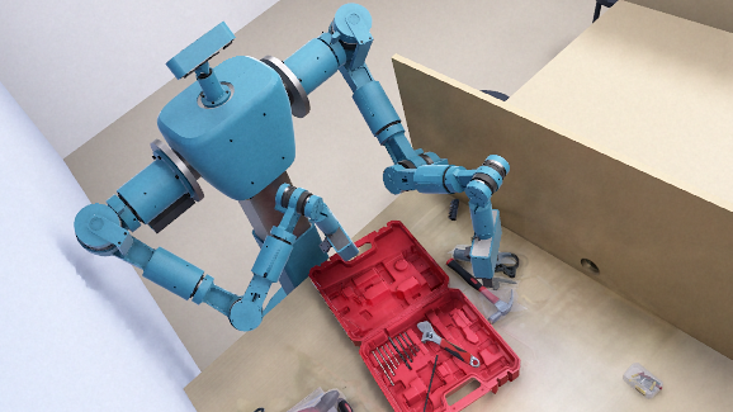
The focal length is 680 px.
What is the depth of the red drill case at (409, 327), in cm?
172.8
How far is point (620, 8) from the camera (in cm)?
228.8
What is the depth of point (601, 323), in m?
1.61
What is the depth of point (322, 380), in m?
1.72
